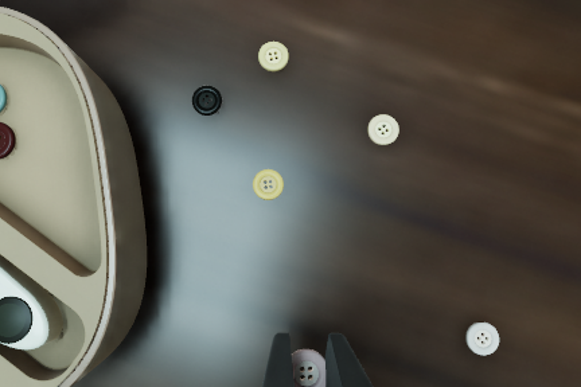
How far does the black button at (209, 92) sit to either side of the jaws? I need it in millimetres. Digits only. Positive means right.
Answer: -30
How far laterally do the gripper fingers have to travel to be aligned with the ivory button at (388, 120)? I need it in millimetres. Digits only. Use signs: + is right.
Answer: +35
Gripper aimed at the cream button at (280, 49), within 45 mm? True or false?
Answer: True.
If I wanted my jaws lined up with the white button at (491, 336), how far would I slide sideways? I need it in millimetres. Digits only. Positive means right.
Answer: +69
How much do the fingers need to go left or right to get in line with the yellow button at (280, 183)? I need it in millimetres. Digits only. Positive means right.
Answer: -4
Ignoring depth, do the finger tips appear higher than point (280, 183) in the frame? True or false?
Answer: False.
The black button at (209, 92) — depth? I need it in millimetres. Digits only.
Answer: 164
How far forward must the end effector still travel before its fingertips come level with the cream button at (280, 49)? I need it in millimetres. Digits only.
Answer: 101
